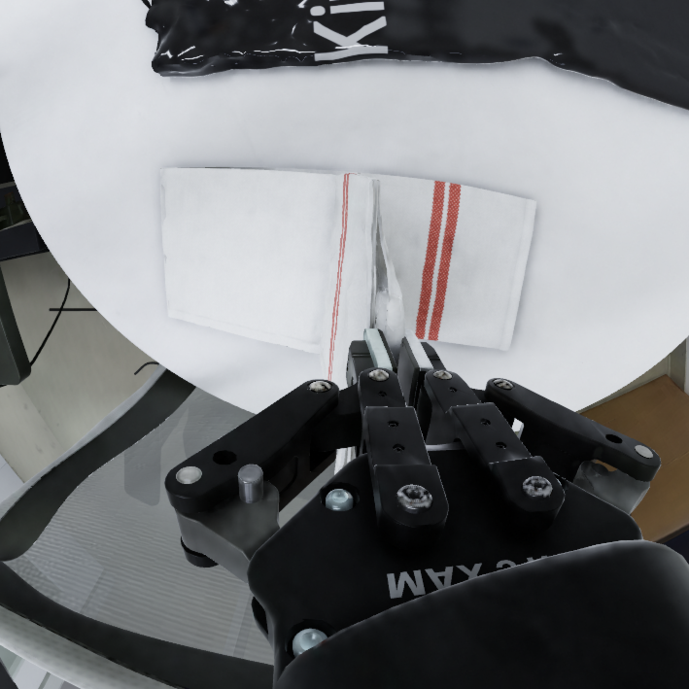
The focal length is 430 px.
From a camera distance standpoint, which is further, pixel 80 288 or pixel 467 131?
pixel 80 288

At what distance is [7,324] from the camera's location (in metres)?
0.40

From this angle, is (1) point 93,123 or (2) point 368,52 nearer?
(2) point 368,52

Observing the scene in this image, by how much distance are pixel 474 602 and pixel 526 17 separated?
39.4 centimetres

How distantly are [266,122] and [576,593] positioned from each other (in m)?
0.37

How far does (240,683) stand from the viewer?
13.2 centimetres

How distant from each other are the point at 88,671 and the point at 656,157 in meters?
0.54

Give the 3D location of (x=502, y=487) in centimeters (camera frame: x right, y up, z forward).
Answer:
(3.1, -2.8, 7.7)

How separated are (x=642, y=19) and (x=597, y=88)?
0.10 meters

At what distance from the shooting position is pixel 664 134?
0.29 m

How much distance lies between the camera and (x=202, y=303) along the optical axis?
0.37m

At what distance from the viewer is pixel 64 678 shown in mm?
112

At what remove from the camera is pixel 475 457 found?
3.58 inches

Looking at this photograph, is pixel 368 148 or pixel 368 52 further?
pixel 368 148

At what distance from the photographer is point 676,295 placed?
360 millimetres

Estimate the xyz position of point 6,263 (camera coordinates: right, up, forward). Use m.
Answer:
(-1.202, 0.284, 1.171)

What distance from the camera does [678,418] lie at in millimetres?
1018

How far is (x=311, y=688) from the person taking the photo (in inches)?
1.55

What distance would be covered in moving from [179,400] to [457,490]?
39.4cm

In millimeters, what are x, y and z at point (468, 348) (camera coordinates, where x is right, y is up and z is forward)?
(120, -4, 400)

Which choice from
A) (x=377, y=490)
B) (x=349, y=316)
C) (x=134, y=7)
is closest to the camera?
(x=377, y=490)

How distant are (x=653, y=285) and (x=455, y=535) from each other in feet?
1.38

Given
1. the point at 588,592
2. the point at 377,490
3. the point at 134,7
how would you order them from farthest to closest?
the point at 134,7 → the point at 377,490 → the point at 588,592
